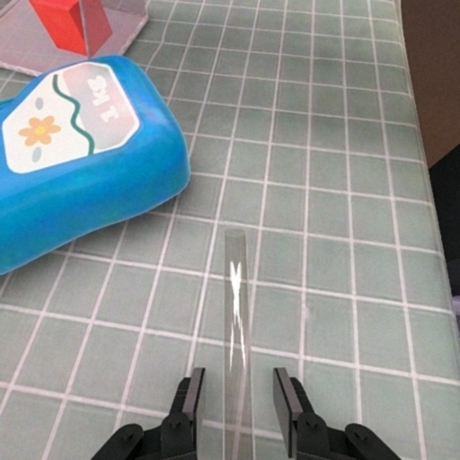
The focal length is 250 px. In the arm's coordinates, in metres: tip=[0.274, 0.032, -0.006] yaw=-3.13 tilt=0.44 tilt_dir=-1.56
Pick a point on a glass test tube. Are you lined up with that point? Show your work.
Glass test tube: at (234, 273)
Spot straight below the gripper: (239, 386)
Error right in the image ≈ -0.003 m
Error up in the image ≈ 0.069 m
Image right, in the arm's axes = (cos(yaw), sin(yaw)) = (cos(-3.13), sin(-3.13)) = (-1.000, -0.012)
Image up, in the arm's axes = (-sin(yaw), cos(yaw)) = (0.012, -1.000)
Move = error right · image right + error up · image up = -0.003 · (-1.000, -0.012) + 0.069 · (0.012, -1.000) = (0.004, -0.069) m
Goal = tip + move = (0.274, 0.032) + (0.004, -0.069) = (0.278, -0.037) m
Distance to move = √(0.004² + (-0.069)²) = 0.069 m
Lined up (within 0.02 m)? 0.069 ≥ 0.02, so no
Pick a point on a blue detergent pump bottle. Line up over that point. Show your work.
Blue detergent pump bottle: at (96, 172)
Spot straight below the gripper: (239, 386)
Error right in the image ≈ -0.088 m
Error up in the image ≈ 0.120 m
Image right, in the arm's axes = (cos(yaw), sin(yaw)) = (cos(-3.13), sin(-3.13)) = (-1.000, -0.012)
Image up, in the arm's axes = (-sin(yaw), cos(yaw)) = (0.012, -1.000)
Move = error right · image right + error up · image up = -0.088 · (-1.000, -0.012) + 0.120 · (0.012, -1.000) = (0.089, -0.119) m
Goal = tip + move = (0.274, 0.032) + (0.089, -0.119) = (0.363, -0.087) m
Distance to move = √(0.089² + (-0.119)²) = 0.149 m
Lined up already (within 0.02 m)? 0.149 ≥ 0.02, so no
